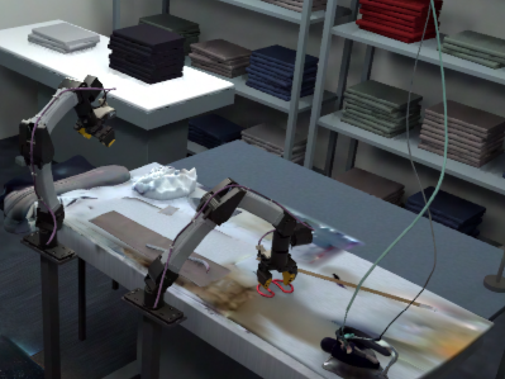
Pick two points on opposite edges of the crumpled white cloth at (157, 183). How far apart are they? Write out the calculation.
Real span ≈ 24.9 cm
Opposite edges: (133, 183), (196, 183)
Span in the image = 196 - 133 = 63 px
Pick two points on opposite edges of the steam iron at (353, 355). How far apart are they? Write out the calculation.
Real span ≈ 21.8 cm
Opposite edges: (320, 342), (388, 369)
Span in the image = √((388 - 320)² + (369 - 342)²) = 73 px
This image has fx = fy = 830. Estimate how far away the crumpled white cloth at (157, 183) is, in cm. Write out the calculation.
Distance from the camera = focal length × real span / span in the image = 830 × 24.9 / 63 = 328.0 cm
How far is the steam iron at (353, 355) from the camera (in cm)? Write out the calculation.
Distance from the camera = focal length × real span / span in the image = 830 × 21.8 / 73 = 247.9 cm
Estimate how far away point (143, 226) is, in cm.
305.7
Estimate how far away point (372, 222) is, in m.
3.216
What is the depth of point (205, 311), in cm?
263.0
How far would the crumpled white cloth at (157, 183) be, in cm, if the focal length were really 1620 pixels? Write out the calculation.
Distance from the camera = focal length × real span / span in the image = 1620 × 24.9 / 63 = 640.3 cm
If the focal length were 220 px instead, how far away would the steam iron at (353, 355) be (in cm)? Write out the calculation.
Distance from the camera = focal length × real span / span in the image = 220 × 21.8 / 73 = 65.7 cm
